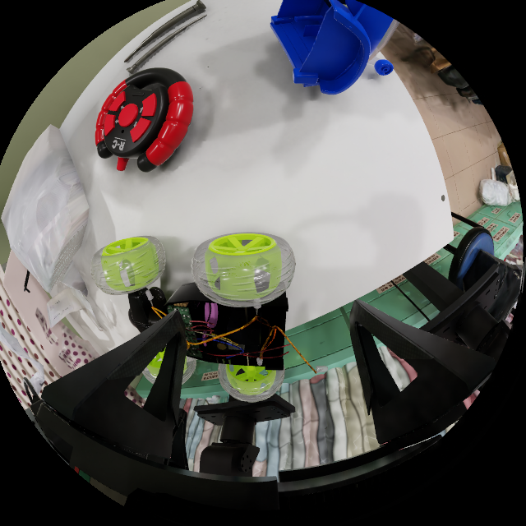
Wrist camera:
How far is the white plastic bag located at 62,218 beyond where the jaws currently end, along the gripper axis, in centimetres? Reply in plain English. In the gripper's forward direction, the gap from the tips to the white plastic bag located at 62,218 measures 6.1cm.
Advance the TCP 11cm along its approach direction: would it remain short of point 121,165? no
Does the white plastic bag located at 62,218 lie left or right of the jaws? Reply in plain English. Measured against the claw, the white plastic bag located at 62,218 lies left.
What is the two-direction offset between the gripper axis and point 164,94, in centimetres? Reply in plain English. Aligning the claw with point 164,94 in the end effector's frame takes 7.1cm left and 13.6cm up.
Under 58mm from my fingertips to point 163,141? no
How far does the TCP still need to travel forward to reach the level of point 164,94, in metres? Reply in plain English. Depth-wise, along the approach, point 164,94 lies in front of the fingers by 0.073m.
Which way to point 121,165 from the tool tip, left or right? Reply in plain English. Point 121,165 lies to the gripper's left.
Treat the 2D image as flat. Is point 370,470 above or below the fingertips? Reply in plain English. Point 370,470 appears below the fingertips in the 2D image.
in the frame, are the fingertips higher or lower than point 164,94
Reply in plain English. In the frame, the fingertips appear lower than point 164,94.
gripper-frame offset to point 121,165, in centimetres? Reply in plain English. Measured from the fingertips in the tool frame, point 121,165 lies 11.9cm left, 8.7cm up and 7.8cm forward.
